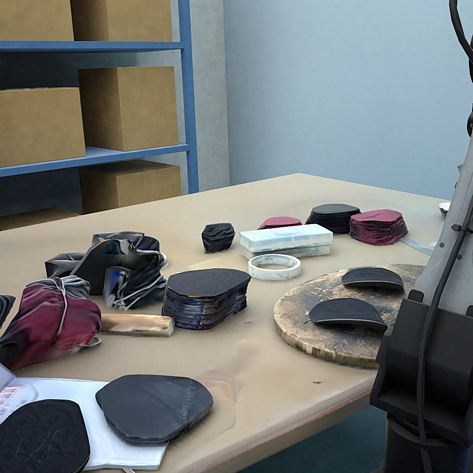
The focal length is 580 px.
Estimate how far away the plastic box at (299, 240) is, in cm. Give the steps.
True size ≈ 17.1 cm
Opposite edges: (241, 247), (332, 237)
Apparent size = √((332 − 241)² + (247 − 237)²) = 92 px
Depth = focal length × true size / apparent size = 580 × 17.1 / 92 = 107.8 cm
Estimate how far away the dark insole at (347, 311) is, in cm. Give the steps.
True size ≈ 9.1 cm
Opposite edges: (312, 308), (380, 314)
Apparent size = √((380 − 312)² + (314 − 308)²) = 68 px
Depth = focal length × true size / apparent size = 580 × 9.1 / 68 = 77.6 cm
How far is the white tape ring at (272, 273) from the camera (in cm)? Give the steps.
True size ≈ 8.7 cm
Opposite edges: (248, 267), (300, 267)
Apparent size = 300 − 248 = 52 px
Depth = focal length × true size / apparent size = 580 × 8.7 / 52 = 97.0 cm
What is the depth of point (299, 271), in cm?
98.0
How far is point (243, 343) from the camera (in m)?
0.741
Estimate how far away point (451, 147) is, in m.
2.485
